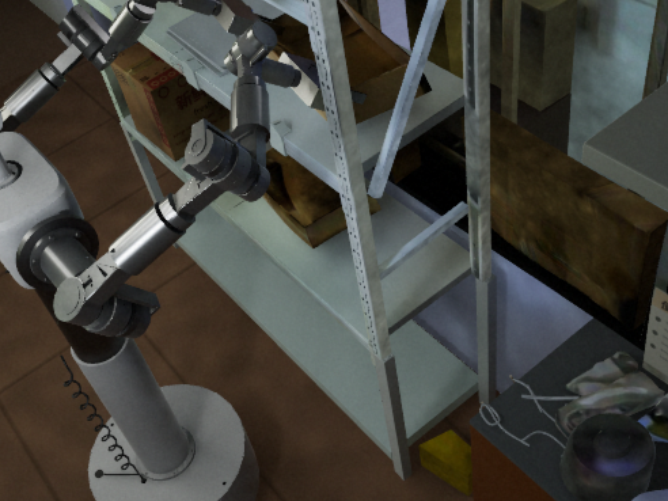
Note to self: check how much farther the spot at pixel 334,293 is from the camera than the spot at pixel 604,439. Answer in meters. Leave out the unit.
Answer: 0.58
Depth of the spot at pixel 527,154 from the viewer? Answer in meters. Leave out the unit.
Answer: 2.06
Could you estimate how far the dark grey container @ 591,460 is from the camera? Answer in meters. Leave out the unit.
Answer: 1.78
